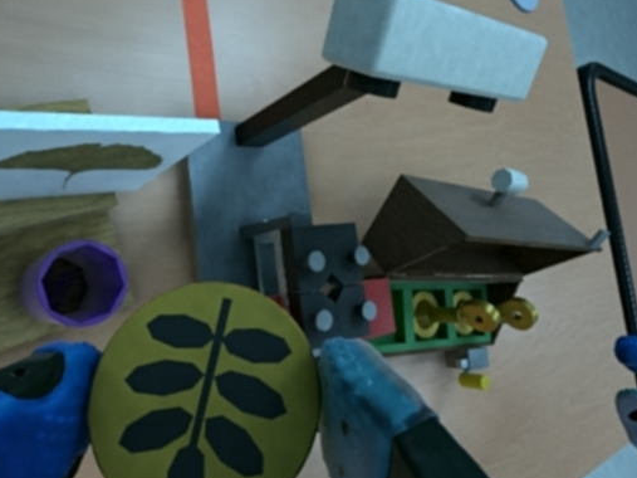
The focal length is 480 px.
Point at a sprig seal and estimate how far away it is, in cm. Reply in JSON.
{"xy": [205, 381], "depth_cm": 8.3}
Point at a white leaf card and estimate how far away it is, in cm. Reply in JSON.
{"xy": [108, 162], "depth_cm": 20.2}
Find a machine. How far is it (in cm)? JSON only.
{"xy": [378, 52], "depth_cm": 16.8}
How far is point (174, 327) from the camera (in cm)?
8.6
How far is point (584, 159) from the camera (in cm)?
66.8
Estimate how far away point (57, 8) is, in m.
0.29
